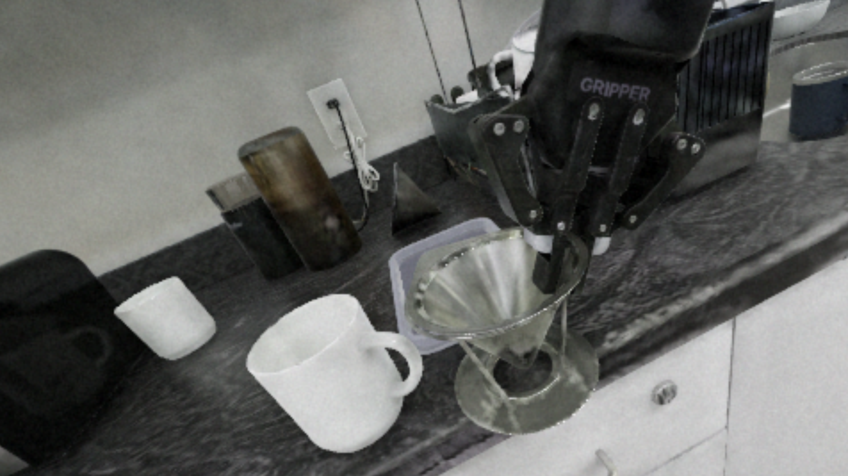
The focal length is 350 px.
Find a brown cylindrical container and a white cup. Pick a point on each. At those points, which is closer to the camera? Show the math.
Brown cylindrical container: at (319, 239), depth ≈ 54.4 cm
White cup: at (305, 368), depth ≈ 20.6 cm
Depths: 20.6 < 54.4
Closer to the camera: white cup
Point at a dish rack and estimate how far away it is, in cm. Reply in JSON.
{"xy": [451, 138], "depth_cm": 61.3}
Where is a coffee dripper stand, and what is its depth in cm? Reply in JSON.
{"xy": [562, 385], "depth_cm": 22.3}
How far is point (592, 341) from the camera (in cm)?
26.4
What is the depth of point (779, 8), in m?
0.85
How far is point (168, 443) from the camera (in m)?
0.33
